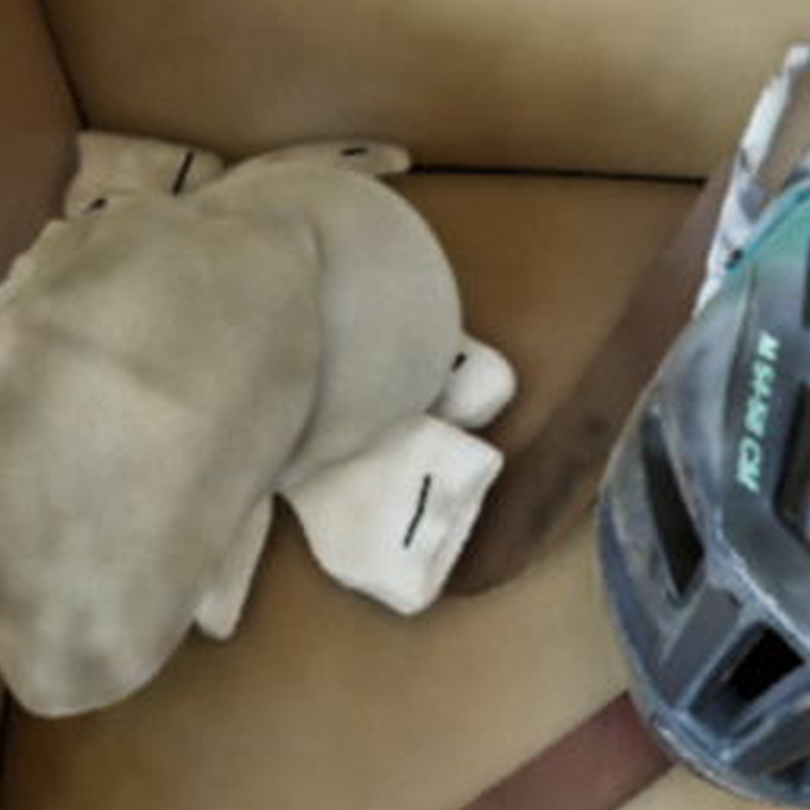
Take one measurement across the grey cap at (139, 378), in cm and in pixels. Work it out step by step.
Real span ≈ 12.9 cm
Opposite edges: (42, 278), (258, 500)
Span in pixels = √((258 − 42)² + (500 − 278)²) = 310 px
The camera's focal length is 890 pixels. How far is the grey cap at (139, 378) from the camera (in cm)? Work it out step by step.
Depth = focal length × real span / span in pixels = 890 × 12.9 / 310 = 37.0 cm
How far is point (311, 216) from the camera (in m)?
0.422
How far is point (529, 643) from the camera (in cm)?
38.3
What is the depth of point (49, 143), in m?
0.460
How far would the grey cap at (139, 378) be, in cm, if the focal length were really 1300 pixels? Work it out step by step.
Depth = focal length × real span / span in pixels = 1300 × 12.9 / 310 = 54.1 cm
